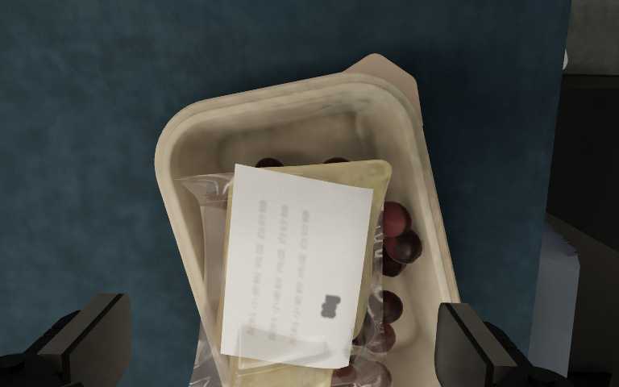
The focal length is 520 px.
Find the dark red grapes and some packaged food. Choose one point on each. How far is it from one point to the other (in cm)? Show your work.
Dark red grapes: at (403, 240), depth ≈ 24.7 cm
Packaged food: at (262, 270), depth ≈ 20.9 cm
Gap in the image plane ≈ 6.4 cm
Depth gap = 24.7 − 20.9 = 3.8 cm
Total distance = √(gap in the image plane² + depth gap²) = √(6.4² + 3.8²) = 7.4 cm
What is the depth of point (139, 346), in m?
0.321
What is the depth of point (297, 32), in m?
0.281
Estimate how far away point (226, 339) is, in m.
0.213
